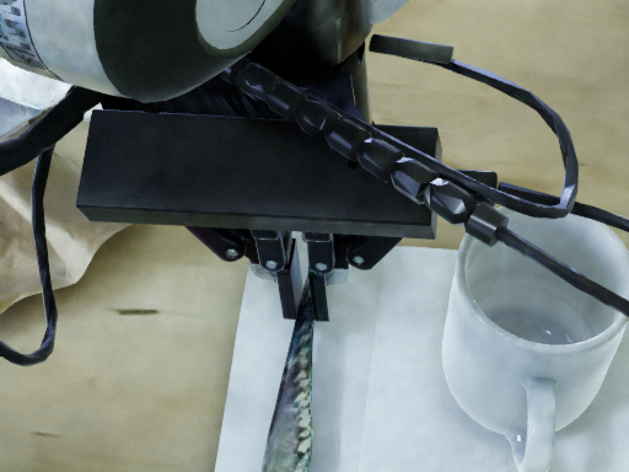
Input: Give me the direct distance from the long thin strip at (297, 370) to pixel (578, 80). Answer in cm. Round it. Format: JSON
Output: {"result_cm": 28}
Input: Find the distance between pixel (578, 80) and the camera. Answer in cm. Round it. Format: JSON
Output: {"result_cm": 94}
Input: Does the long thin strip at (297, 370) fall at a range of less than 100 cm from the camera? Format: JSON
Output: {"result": true}
